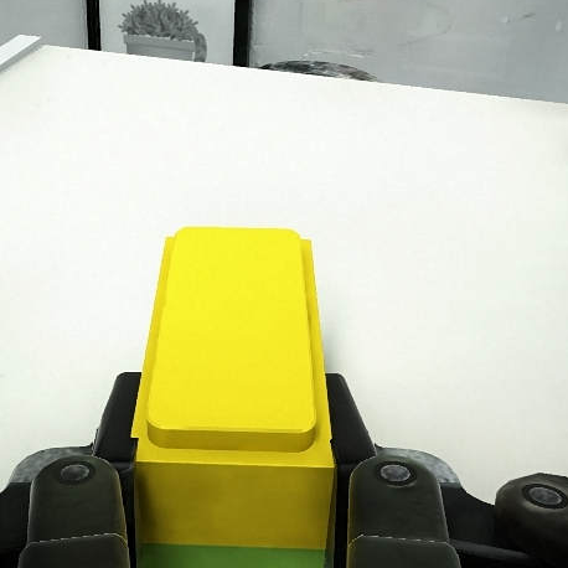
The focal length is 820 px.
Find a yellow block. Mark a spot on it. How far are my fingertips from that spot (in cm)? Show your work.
Where the fingertips would meet: at (230, 416), depth ≈ 16.0 cm
Yellow block: at (256, 372), depth ≈ 13.5 cm
Ahead = object depth − fingertip depth = 13.5 − 16.0 = -2.5 cm
Right of the fingertips ≈ 0.4 cm
Down from the fingertips ≈ -1.4 cm
Distance = √(ahead² + right² + down²) = √((-2.5)² + 0.4² + (-1.4)²) = 2.9 cm
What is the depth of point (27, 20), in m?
1.34
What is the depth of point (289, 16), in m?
1.20
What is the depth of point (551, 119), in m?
0.33
